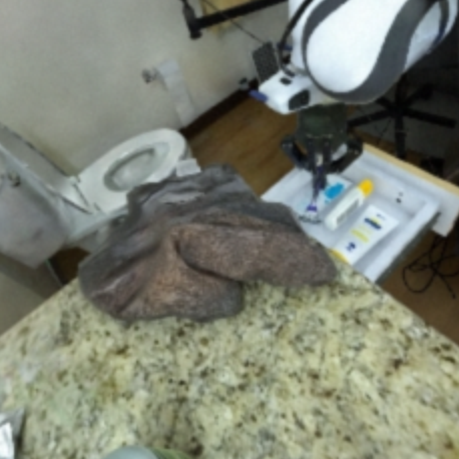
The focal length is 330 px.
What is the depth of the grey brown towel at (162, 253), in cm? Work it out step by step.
Physical span ≈ 31.8 cm
Edges: (80, 282), (292, 209)
Span in the image = √((292 − 80)² + (282 − 209)²) = 224 px
Distance = focal length × physical span ÷ span in the image = 330 × 31.8 ÷ 224 = 46.8 cm
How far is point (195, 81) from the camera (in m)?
1.84
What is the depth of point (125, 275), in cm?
44.3
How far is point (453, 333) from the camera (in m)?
1.08
